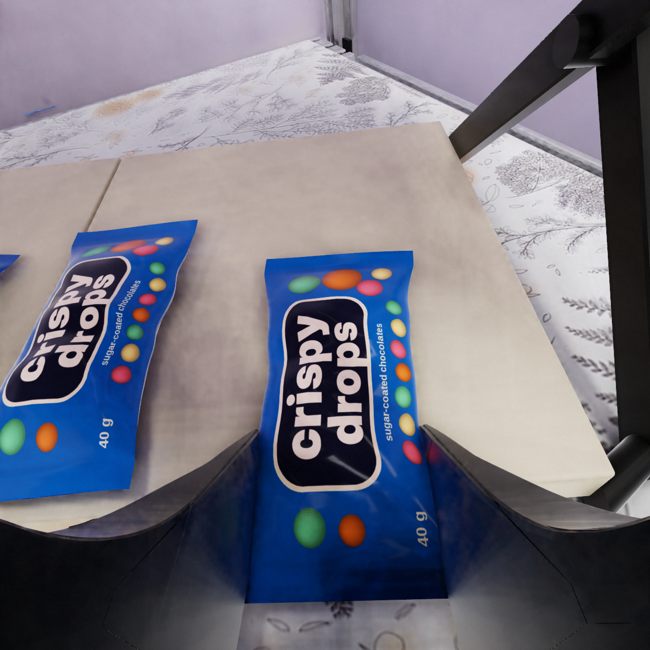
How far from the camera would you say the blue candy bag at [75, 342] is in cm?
16.5
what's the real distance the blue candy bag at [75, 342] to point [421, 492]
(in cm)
13.8
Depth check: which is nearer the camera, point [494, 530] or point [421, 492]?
point [494, 530]
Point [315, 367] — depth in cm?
14.6
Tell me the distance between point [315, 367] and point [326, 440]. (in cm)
2.6
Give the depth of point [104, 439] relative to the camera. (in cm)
14.5
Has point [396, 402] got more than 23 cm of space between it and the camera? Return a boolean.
false
